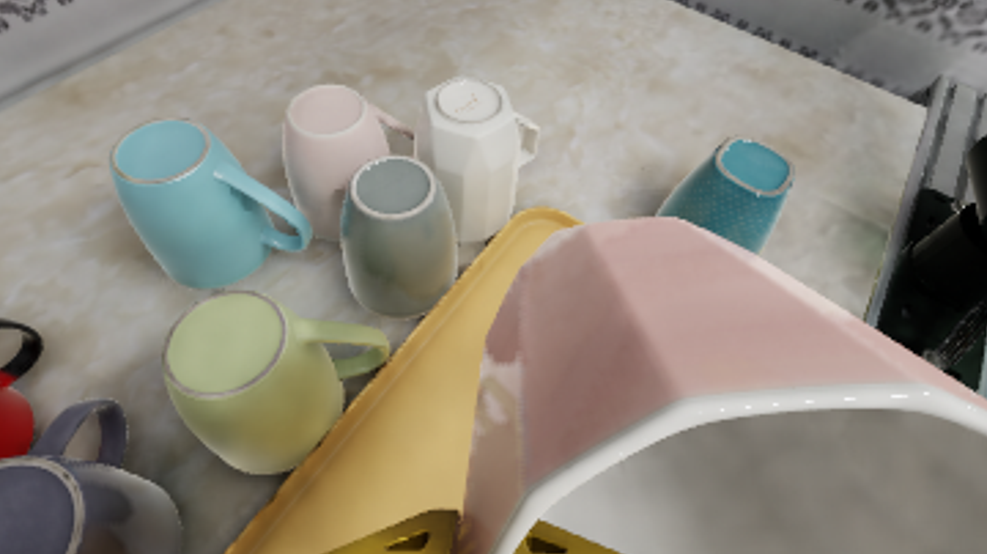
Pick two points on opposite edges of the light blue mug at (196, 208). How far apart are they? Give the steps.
True size ≈ 8.8 cm
Edge pixels: (150, 254), (241, 164)
Size in the image = √((241 - 150)² + (254 - 164)²) = 128 px
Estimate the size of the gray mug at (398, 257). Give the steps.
True size ≈ 11.4 cm
Edge pixels: (398, 156), (398, 318)
Size in the image = 318 - 156 = 162 px
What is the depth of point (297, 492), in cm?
31.1
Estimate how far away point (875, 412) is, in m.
0.099
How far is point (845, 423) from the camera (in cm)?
10.9
